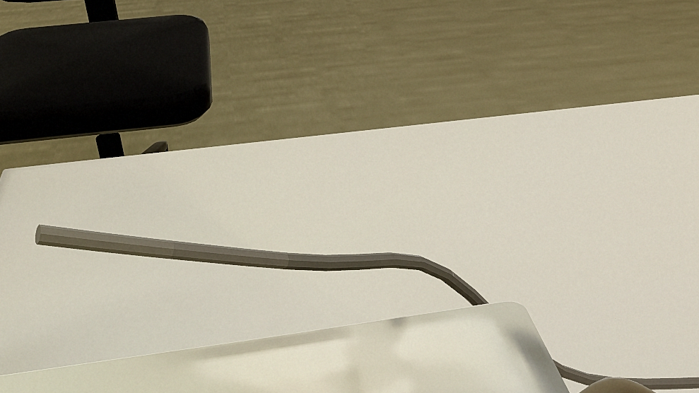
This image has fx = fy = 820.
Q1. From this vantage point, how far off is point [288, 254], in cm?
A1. Its depth is about 26.6 cm.

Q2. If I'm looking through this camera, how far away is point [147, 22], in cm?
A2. I'd estimate 178.5 cm.

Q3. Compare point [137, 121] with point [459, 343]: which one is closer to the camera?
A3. Point [459, 343] is the nearer one.

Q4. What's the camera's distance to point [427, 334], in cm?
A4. The camera is 25.7 cm from point [427, 334].

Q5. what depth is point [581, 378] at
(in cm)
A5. Estimated at 38.4 cm.

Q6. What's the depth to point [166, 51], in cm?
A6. Roughly 163.4 cm from the viewpoint.

